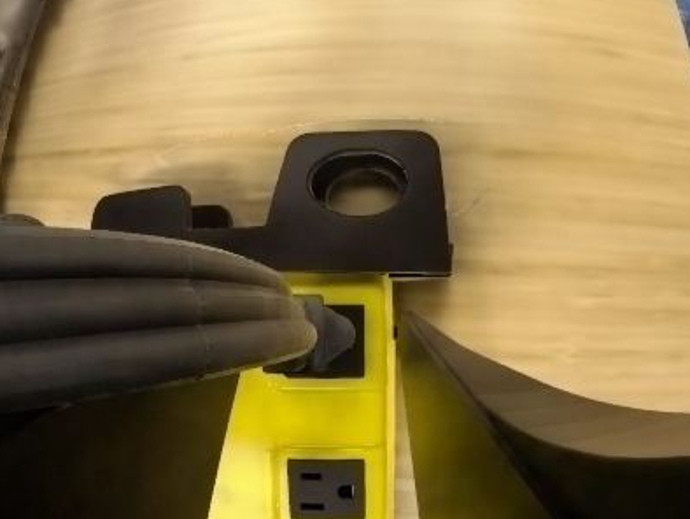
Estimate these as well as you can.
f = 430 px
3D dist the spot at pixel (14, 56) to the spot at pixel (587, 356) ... 0.409 meters.
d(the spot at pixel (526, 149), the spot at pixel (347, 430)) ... 0.143 meters.
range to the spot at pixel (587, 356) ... 0.168 meters.
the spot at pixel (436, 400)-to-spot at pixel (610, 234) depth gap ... 0.107 meters.
